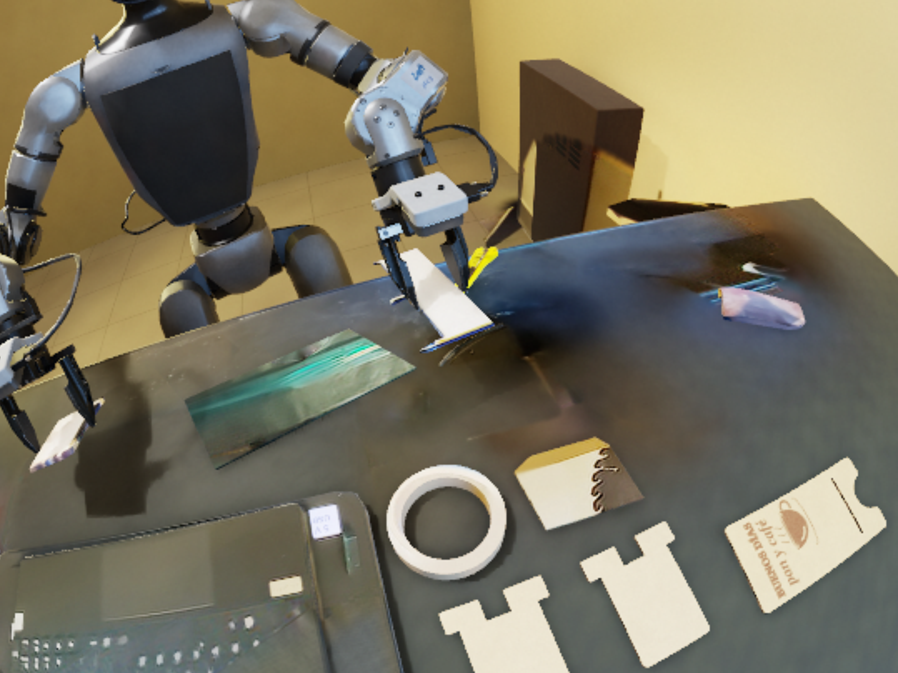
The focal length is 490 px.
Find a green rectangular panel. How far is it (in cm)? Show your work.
Position in the image: (239, 405)
Edges: (200, 435), (378, 346)
Size in the image = sqrt((378 - 200)^2 + (435 - 346)^2) = 199 px
True size ≈ 21.7 cm
Depth = focal length * true size / size in the image = 490 * 21.7 / 199 = 53.4 cm
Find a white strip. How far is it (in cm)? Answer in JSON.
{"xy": [435, 299], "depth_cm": 47.8}
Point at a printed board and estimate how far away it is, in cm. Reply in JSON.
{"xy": [817, 510], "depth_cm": 33.4}
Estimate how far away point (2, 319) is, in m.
0.37
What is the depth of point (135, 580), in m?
0.36
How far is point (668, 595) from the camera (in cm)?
32.5
